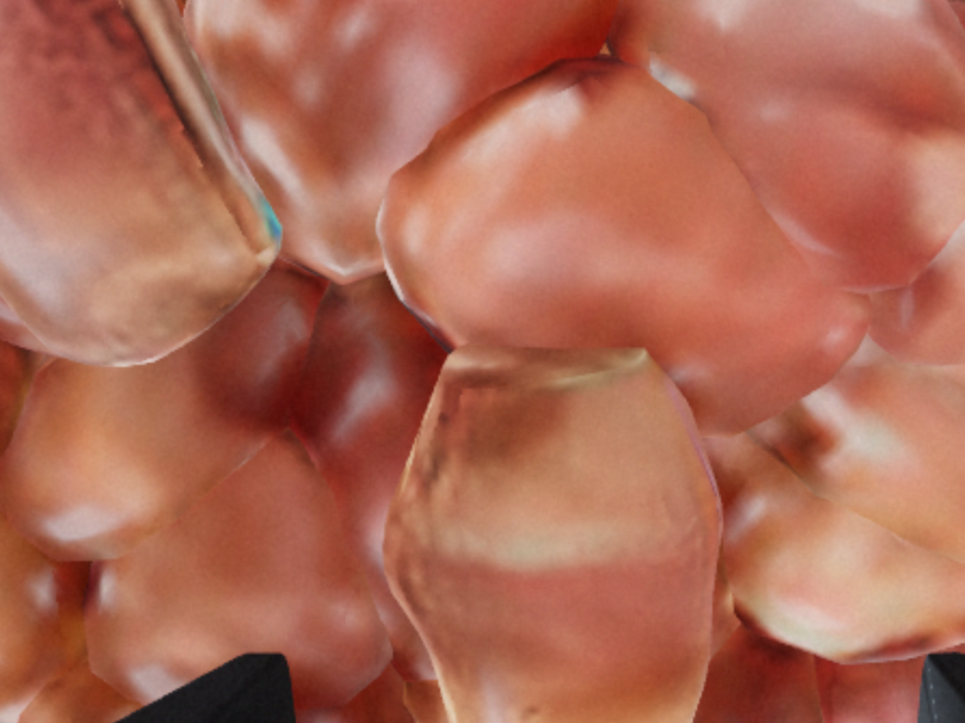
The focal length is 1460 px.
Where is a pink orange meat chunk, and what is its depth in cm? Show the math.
Position in the image: (581, 516)
Endpoints: (382, 555), (716, 564)
Apparent span = sqrt((716 - 382)**2 + (564 - 555)**2) = 334 px
Actual span ~ 2.3 cm
Distance = focal length * actual span / apparent span = 1460 * 2.3 / 334 = 10.1 cm
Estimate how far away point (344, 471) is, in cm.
11.1
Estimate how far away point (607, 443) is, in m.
0.10
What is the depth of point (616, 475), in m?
0.10
